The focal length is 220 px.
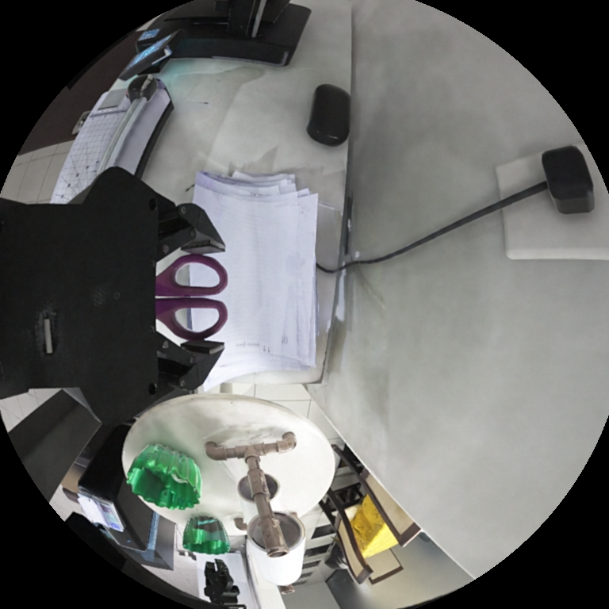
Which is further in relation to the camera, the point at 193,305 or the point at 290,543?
the point at 290,543

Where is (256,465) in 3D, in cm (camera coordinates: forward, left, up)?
(35.0, 9.4, -31.3)

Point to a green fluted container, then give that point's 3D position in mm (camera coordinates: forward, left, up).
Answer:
(149,482), at (314, 365, -419)

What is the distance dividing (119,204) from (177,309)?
0.108m

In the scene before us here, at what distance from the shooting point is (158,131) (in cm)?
21.1

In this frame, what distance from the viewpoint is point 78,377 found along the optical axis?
0.036 metres

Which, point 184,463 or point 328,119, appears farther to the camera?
point 184,463

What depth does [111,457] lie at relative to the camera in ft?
2.350

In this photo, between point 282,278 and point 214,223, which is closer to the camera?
point 214,223

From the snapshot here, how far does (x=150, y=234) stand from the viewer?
2.64 inches

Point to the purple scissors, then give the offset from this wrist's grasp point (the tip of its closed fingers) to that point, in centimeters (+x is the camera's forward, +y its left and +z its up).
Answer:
(170, 311), offset (-1.9, 2.8, -1.0)

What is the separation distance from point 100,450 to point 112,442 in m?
0.120

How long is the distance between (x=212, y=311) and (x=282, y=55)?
1.591 ft

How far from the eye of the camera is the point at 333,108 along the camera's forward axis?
27.6 centimetres

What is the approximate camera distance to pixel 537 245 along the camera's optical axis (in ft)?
0.268

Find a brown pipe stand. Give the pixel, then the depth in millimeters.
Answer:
(212, 449), 381 millimeters

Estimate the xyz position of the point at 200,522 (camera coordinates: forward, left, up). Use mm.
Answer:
(371, 301, -628)

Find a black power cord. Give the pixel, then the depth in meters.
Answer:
[529,193], 0.071 meters

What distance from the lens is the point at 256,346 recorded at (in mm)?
291

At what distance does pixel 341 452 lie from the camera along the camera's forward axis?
1.515 meters

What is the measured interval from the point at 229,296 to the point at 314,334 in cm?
11.4
